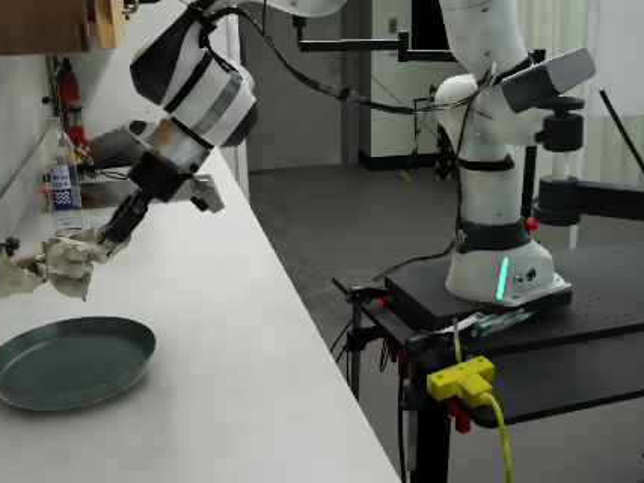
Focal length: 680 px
The z-distance from the camera to the beige kitchen towel at pixel [38, 260] is 96.5 centimeters.
By my estimate, the dark green plate at pixel [47, 358] is 110.1 centimeters from the camera.
The spot at [144, 133] has a depth from the camera of 101.9 centimeters.
Seen from the camera, the fire extinguisher at pixel [71, 107] lies further off than the clear water bottle at pixel [59, 157] by about 92.0 centimeters.
Between the spot at [551, 421] and the spot at [257, 477], the greater distance from the camera belongs to the spot at [551, 421].
From the viewpoint of this photo, the spot at [398, 353] is 140.2 centimeters away.
